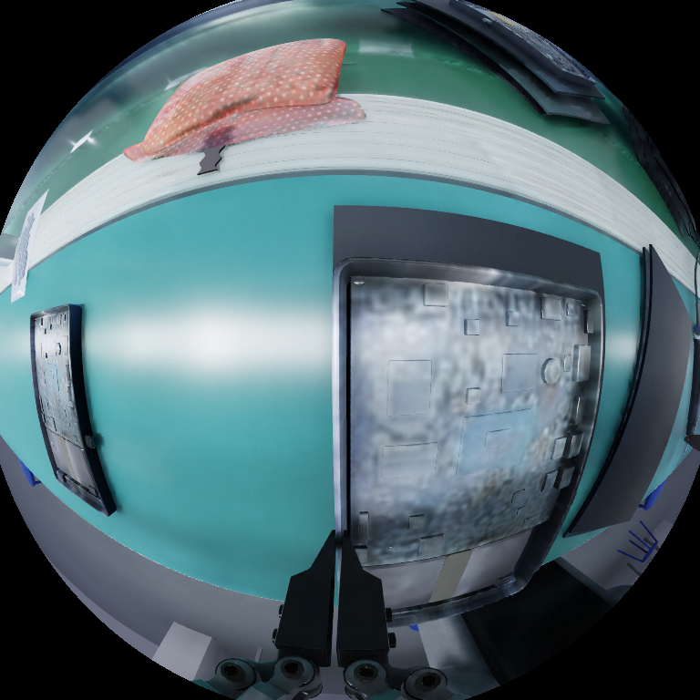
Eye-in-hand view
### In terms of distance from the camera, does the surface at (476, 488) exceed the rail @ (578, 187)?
no

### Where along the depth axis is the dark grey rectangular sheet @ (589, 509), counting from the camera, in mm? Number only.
136

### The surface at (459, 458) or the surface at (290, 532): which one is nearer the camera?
surface at (459, 458)

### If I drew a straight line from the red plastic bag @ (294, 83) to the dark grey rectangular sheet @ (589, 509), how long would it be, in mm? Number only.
451

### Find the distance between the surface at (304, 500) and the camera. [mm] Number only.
144

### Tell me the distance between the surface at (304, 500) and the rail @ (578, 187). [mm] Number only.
334

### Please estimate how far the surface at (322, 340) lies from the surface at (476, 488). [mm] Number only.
108

